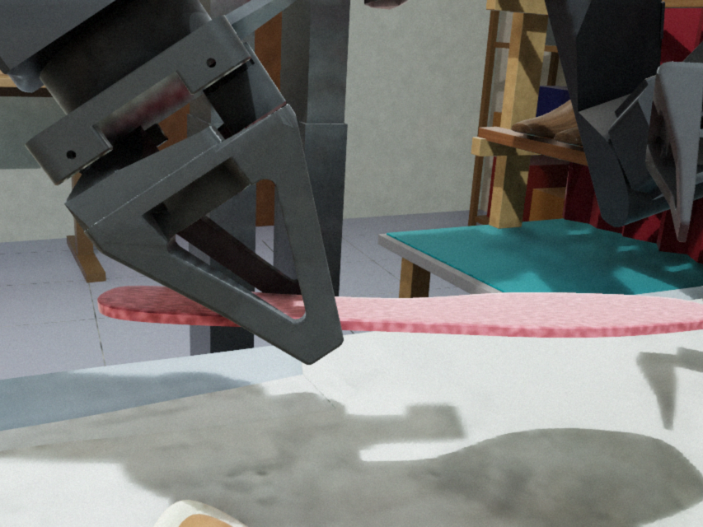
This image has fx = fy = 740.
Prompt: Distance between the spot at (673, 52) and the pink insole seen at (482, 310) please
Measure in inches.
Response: Roughly 43.7 inches

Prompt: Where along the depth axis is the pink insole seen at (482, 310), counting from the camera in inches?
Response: Roughly 10.8 inches

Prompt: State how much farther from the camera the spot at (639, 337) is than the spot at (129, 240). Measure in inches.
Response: Roughly 12.6 inches

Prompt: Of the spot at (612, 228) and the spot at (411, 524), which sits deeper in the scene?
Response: The spot at (612, 228)

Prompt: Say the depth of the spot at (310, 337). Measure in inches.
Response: Roughly 9.3 inches

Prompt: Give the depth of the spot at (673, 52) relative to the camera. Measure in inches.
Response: Roughly 47.4 inches

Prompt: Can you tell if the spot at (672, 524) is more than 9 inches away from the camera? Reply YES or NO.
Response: YES

